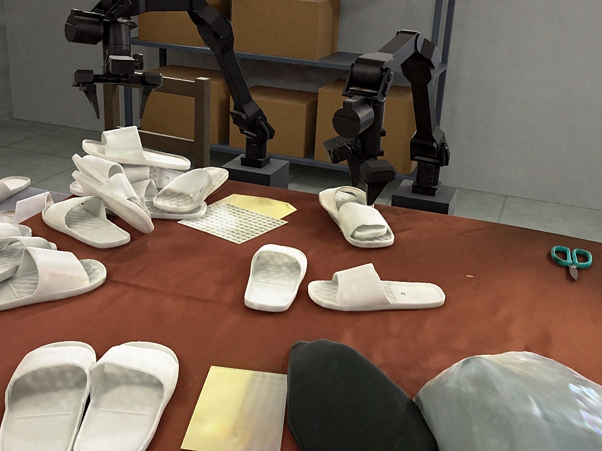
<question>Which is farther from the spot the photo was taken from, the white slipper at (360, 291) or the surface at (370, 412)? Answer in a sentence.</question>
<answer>Comparing the white slipper at (360, 291) with the surface at (370, 412), the object at greater depth is the white slipper at (360, 291).</answer>
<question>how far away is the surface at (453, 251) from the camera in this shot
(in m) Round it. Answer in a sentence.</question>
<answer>Measured from the camera, the surface at (453, 251) is 1.5 m away.</answer>
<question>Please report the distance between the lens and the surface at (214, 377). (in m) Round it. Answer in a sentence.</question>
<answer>The surface at (214, 377) appears at a camera distance of 1.0 m.</answer>
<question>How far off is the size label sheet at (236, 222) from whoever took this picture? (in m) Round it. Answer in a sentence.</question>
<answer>The size label sheet at (236, 222) appears at a camera distance of 1.6 m.</answer>
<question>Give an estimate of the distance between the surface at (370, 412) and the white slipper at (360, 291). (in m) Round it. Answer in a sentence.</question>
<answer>The vector from the surface at (370, 412) to the white slipper at (360, 291) has a length of 0.4 m.</answer>
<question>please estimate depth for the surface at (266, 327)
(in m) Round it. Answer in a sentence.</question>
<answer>The depth of the surface at (266, 327) is 1.2 m.</answer>
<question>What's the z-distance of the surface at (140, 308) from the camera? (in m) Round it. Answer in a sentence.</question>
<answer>The camera sees the surface at (140, 308) at a depth of 1.2 m.</answer>
